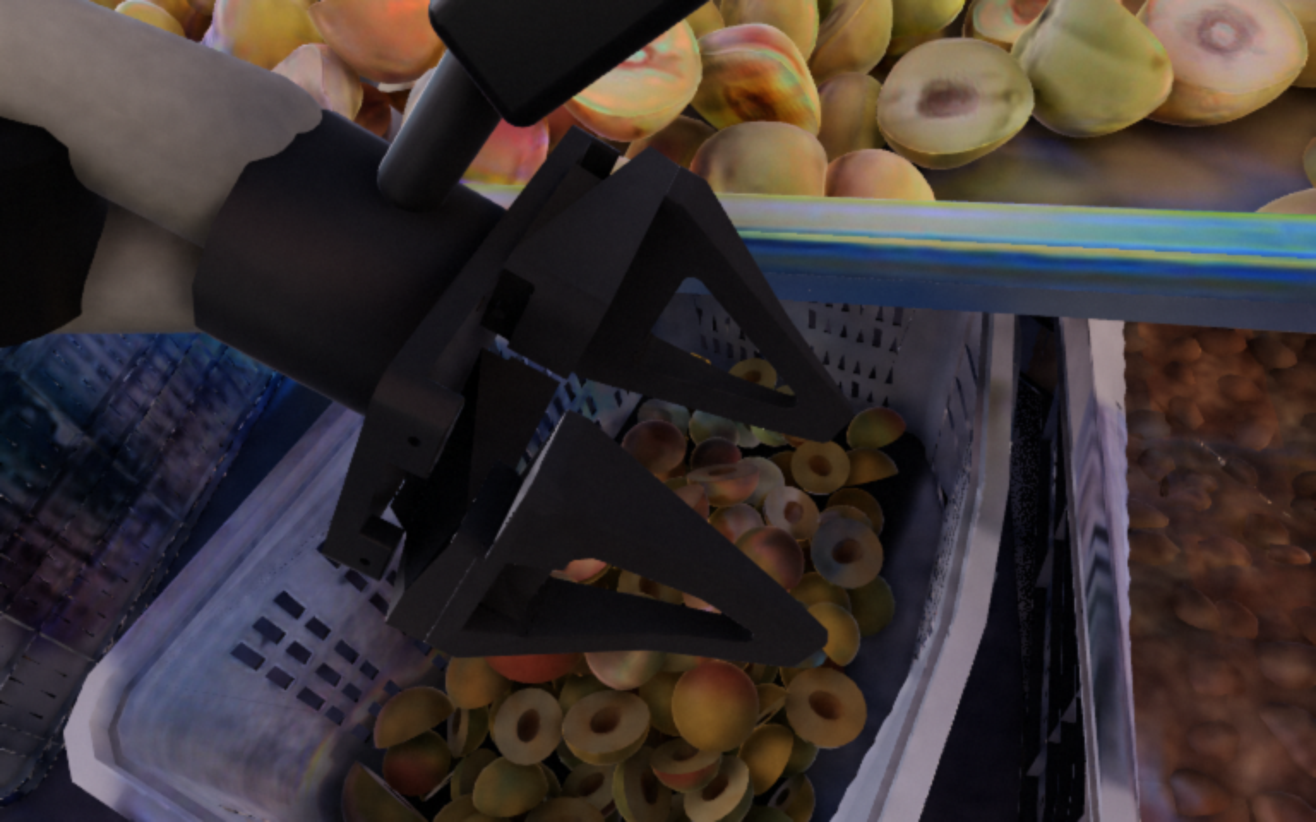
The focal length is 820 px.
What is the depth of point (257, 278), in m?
0.16
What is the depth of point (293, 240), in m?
0.16
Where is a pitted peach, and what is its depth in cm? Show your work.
Location: (614, 718)
Edges: (562, 727), (649, 727)
Size in pixels = 649 - 562 = 87 px
Real size ≈ 5.5 cm
Distance = focal length * real size / size in pixels = 820 * 5.5 / 87 = 51.8 cm
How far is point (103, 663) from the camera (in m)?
0.40
